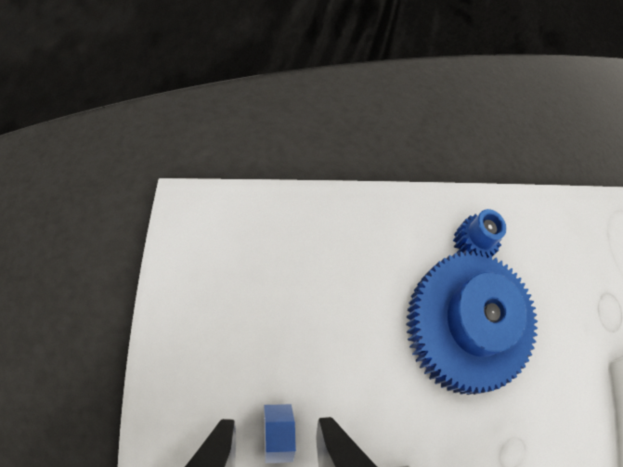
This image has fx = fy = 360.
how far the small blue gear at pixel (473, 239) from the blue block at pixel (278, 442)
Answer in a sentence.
The actual distance between the small blue gear at pixel (473, 239) and the blue block at pixel (278, 442) is close to 117 mm.
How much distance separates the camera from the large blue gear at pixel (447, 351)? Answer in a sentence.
The distance between the lens and the large blue gear at pixel (447, 351) is 133 mm.
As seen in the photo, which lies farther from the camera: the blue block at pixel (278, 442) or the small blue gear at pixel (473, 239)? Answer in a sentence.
Depth comparison of the blue block at pixel (278, 442) and the small blue gear at pixel (473, 239): the farther is the small blue gear.
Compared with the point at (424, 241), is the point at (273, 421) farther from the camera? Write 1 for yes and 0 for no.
0
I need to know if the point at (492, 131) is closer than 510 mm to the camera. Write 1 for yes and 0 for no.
1
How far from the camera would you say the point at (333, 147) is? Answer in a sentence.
From the viewpoint of this photo, the point at (333, 147) is 196 mm away.
